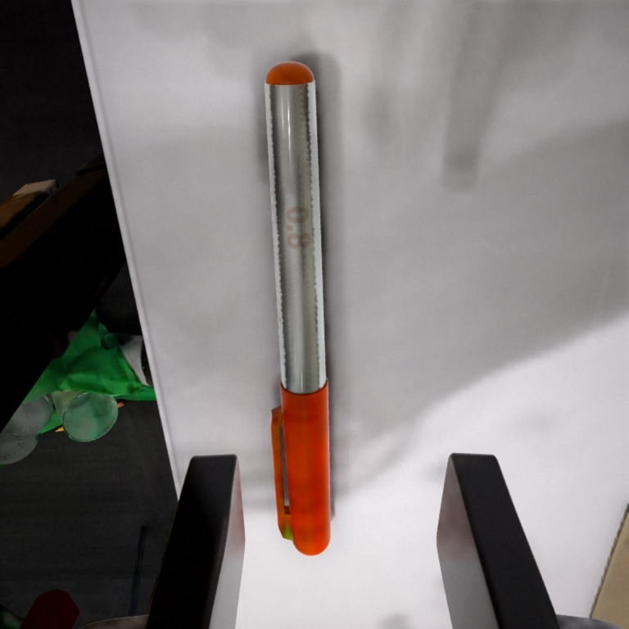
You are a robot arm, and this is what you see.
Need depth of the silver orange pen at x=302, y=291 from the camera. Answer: Approx. 0.134m.
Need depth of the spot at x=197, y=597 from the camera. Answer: Approx. 0.069m.
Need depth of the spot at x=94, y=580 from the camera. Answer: Approx. 1.357m.
